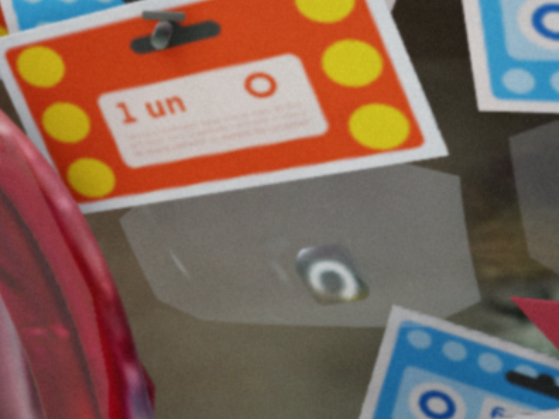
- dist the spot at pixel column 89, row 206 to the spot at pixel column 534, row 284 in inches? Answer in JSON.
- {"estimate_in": 8.7}
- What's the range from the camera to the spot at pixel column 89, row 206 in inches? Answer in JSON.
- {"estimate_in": 28.3}
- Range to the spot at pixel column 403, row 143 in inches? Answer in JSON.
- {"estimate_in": 27.3}
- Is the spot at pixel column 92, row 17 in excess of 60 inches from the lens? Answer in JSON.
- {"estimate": false}
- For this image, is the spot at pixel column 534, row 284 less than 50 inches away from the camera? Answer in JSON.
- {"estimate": true}
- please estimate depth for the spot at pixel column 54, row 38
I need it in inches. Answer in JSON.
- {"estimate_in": 27.5}
